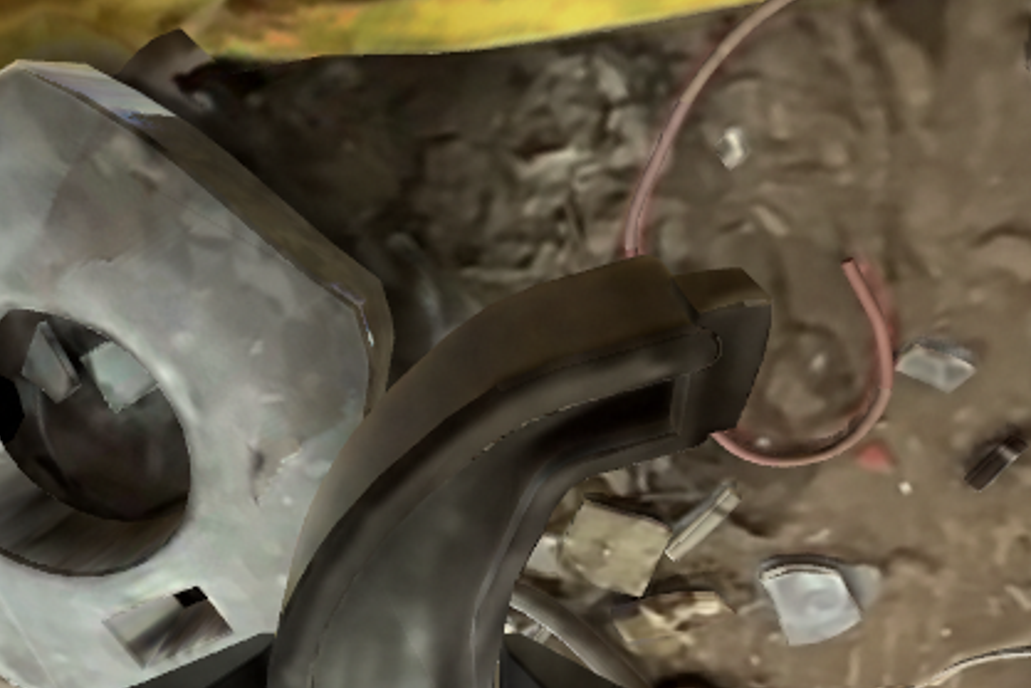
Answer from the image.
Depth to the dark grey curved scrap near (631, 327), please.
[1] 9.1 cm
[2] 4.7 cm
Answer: 1
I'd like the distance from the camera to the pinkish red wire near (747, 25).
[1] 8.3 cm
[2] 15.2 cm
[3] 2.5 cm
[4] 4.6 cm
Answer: 2
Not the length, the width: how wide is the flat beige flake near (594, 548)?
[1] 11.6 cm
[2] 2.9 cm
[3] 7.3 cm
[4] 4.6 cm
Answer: 2
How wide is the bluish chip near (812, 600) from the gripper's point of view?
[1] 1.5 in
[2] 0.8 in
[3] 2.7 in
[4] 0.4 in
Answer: 2
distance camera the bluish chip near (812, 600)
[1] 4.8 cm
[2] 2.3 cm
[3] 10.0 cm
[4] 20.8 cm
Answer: 4
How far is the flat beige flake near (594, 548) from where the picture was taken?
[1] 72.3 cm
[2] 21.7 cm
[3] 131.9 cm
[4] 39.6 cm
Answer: 2
